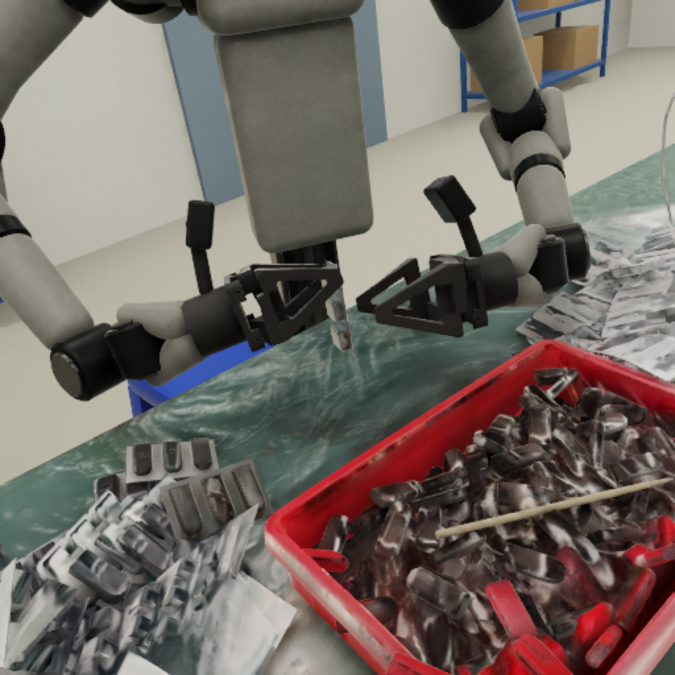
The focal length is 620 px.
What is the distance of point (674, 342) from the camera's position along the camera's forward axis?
1.957 ft

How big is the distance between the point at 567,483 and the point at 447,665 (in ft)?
0.584

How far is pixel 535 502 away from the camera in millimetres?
476

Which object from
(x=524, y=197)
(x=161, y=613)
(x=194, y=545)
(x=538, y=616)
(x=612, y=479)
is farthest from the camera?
(x=524, y=197)

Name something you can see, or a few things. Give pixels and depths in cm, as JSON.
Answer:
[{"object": "blister pack", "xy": [133, 537], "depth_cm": 51.6}]

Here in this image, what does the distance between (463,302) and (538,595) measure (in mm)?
247

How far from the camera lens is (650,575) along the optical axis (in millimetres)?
409

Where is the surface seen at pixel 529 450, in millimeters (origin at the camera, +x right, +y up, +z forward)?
(158, -93, 510)

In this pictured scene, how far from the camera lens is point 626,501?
19.27 inches

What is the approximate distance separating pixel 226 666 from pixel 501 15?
730mm

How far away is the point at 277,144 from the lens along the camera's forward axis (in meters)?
0.786

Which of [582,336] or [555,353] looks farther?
[582,336]

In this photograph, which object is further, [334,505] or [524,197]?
[524,197]

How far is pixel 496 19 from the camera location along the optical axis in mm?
729

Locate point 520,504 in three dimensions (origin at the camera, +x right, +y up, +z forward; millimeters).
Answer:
(140, -128, 476)

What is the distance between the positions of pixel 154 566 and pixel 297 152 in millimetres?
525

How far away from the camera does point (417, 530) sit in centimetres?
46.7

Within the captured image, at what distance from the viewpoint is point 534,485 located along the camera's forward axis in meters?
0.482
